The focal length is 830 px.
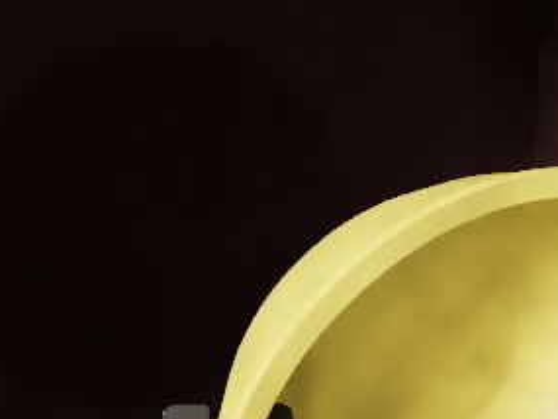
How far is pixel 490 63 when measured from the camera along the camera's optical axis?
248 mm

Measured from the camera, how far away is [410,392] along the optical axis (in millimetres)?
177

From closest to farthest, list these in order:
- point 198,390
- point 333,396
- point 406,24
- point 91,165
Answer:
1. point 333,396
2. point 91,165
3. point 406,24
4. point 198,390

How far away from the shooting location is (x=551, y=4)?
0.234m

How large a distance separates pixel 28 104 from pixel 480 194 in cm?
12.0

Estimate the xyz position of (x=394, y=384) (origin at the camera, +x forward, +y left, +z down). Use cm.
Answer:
(17.4, -2.4, 3.6)

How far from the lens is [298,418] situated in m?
0.167

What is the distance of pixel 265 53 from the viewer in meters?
0.219

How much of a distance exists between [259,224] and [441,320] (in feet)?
0.256

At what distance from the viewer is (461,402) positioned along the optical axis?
0.605 feet

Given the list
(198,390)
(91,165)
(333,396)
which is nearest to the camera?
(333,396)

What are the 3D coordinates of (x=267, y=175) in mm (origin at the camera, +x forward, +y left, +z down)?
(233, 3, -10)

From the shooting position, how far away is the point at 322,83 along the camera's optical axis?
0.229 meters

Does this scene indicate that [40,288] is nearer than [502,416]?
No

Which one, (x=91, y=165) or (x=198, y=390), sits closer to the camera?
(x=91, y=165)

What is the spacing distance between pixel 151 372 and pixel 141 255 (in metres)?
0.039

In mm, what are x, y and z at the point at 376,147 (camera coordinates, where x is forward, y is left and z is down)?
(244, -28, -18)

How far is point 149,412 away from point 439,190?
146 millimetres

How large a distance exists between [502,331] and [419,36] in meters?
0.092

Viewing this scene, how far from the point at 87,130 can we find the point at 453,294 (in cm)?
9.8

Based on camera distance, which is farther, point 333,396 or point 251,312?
point 251,312

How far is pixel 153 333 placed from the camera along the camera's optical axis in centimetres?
23.9

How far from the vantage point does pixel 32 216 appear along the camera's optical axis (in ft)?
0.691
